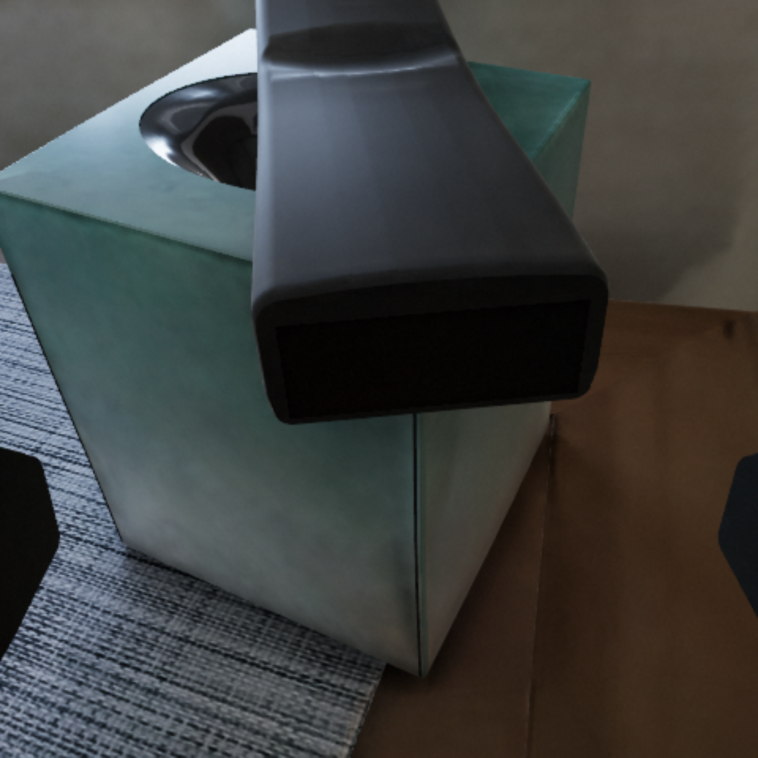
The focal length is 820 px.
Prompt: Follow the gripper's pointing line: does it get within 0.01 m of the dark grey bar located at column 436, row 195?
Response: nope

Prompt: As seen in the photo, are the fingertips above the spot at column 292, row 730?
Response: Yep.

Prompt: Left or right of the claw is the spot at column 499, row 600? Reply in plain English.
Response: Right, as far as I can tell.

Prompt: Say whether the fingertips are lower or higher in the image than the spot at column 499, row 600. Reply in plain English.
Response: In the image, the fingertips appear higher than the spot at column 499, row 600.

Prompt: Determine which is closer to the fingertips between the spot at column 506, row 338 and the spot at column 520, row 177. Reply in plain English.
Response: The answer is the spot at column 506, row 338.

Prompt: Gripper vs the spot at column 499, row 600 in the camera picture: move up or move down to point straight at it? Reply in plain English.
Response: Looks like down.

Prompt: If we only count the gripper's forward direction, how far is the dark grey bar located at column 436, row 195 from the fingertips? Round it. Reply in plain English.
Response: 0.05 m ahead.

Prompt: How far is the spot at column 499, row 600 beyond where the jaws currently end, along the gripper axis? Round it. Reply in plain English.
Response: The spot at column 499, row 600: 0.11 m.

